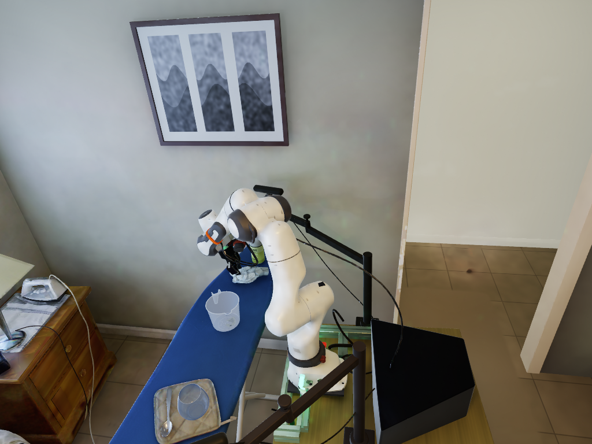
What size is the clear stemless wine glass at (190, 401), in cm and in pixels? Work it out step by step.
Actual size ≈ 10.0 cm
Endpoints: (177, 401), (209, 401)
Apparent size = 209 - 177 = 32 px
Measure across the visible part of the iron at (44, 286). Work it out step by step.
Actual size ≈ 14.5 cm
Endpoints: (44, 277), (44, 302)
Apparent size = 302 - 277 = 25 px
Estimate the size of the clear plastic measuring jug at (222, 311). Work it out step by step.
Actual size ≈ 15.9 cm
Endpoints: (221, 291), (223, 331)
Apparent size = √((223 - 221)² + (331 - 291)²) = 40 px
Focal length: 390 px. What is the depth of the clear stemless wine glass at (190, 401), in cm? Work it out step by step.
Distance = focal length · actual size / apparent size = 390 · 10.0 / 32 = 121.9 cm
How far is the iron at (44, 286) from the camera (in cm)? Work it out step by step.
Distance = focal length · actual size / apparent size = 390 · 14.5 / 25 = 226.2 cm
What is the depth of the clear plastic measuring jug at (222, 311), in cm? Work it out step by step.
Distance = focal length · actual size / apparent size = 390 · 15.9 / 40 = 155.0 cm
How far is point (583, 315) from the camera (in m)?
2.08
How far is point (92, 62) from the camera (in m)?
1.80
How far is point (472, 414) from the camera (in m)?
1.33
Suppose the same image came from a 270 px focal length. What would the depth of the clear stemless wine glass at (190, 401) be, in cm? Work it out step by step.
Distance = focal length · actual size / apparent size = 270 · 10.0 / 32 = 84.4 cm
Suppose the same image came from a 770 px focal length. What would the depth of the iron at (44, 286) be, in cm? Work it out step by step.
Distance = focal length · actual size / apparent size = 770 · 14.5 / 25 = 446.6 cm
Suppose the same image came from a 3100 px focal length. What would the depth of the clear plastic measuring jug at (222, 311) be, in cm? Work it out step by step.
Distance = focal length · actual size / apparent size = 3100 · 15.9 / 40 = 1232.2 cm
